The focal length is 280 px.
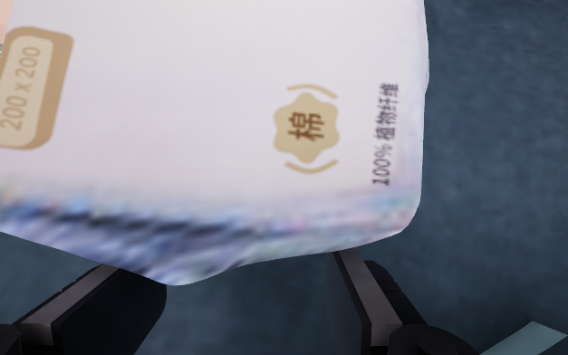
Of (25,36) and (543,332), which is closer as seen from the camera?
(25,36)

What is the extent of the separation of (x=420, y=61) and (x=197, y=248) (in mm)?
61

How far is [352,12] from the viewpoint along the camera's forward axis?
0.062m

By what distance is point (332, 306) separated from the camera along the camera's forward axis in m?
0.072

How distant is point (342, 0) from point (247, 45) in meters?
0.024

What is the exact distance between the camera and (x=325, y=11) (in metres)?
0.062

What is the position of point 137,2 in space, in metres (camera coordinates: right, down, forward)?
(-0.032, -0.039, 0.063)

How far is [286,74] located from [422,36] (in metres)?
0.032

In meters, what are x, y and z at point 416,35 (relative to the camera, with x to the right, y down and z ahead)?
(0.029, -0.031, 0.061)

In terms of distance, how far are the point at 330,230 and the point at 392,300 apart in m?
0.022

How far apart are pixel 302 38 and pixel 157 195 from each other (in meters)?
0.044

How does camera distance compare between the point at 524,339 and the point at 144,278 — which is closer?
the point at 144,278

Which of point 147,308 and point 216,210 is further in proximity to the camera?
point 147,308

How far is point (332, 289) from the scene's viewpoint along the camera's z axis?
0.074 m

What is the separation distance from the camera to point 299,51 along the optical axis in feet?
0.198

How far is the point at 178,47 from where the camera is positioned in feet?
0.199

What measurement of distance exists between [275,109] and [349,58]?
0.019 m

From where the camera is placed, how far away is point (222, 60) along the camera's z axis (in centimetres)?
6.0

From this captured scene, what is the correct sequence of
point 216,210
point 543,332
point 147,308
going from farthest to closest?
point 543,332 → point 147,308 → point 216,210

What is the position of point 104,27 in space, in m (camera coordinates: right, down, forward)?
(-0.039, -0.033, 0.062)

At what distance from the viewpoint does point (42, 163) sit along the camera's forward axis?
0.056 meters

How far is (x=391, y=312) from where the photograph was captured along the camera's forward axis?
0.160 feet

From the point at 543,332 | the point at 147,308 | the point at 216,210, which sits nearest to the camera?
the point at 216,210
